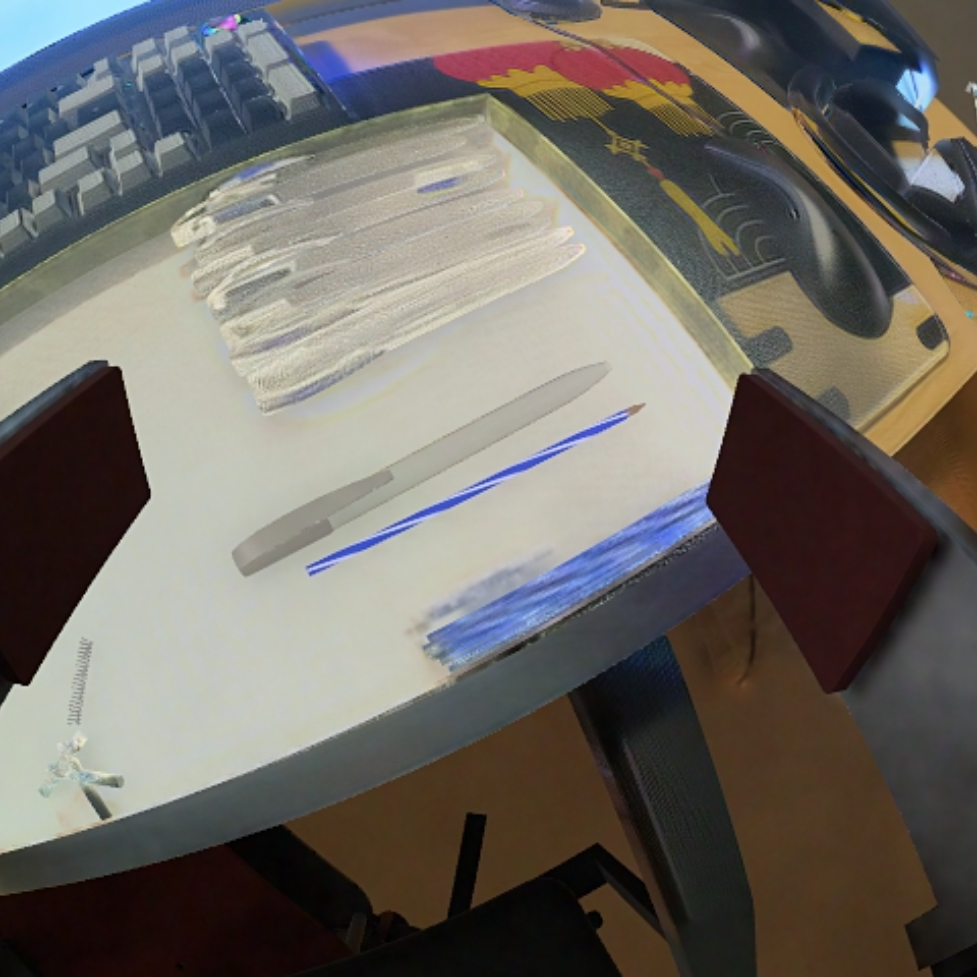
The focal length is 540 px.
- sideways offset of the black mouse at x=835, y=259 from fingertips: Right 18 centimeters
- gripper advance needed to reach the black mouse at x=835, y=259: 13 centimeters
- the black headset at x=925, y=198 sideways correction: Right 31 centimeters
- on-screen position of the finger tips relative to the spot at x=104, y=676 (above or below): Above
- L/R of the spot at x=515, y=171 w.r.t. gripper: Right
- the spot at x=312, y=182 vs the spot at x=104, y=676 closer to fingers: The spot at x=104, y=676
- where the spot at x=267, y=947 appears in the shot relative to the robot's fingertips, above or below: Below
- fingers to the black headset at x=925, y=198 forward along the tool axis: 20 centimeters
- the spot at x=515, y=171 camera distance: 20 centimeters
